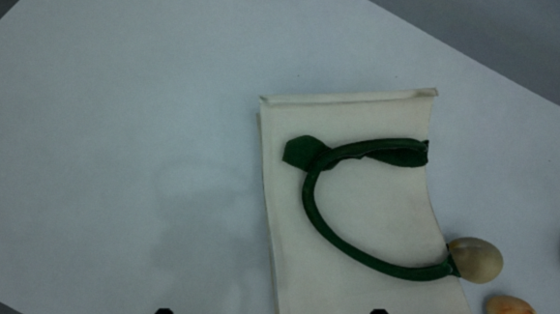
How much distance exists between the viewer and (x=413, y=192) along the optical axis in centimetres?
36.6

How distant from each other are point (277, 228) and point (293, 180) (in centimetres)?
6.2

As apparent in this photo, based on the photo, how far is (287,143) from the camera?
12.15 inches

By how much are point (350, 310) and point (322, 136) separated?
20.1 centimetres

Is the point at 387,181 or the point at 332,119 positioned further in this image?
the point at 387,181

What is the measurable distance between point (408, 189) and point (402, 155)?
0.160 feet

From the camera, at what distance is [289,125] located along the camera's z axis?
12.52 inches

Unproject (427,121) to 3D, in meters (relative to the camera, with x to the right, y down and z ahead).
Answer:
(0.190, -0.047, 0.357)

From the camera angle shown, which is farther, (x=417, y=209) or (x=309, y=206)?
(x=417, y=209)

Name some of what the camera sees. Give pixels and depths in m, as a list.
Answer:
- beige bag [344, 159]: 0.345 m

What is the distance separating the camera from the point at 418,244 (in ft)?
1.137

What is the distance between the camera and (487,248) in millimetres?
363

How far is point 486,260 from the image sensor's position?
1.168 feet

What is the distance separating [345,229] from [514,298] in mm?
269

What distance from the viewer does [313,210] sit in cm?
31.3

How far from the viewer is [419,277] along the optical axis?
318 mm

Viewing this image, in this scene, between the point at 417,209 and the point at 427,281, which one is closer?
the point at 427,281

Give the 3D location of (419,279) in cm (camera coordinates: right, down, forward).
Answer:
(15.8, 14.1, 31.8)
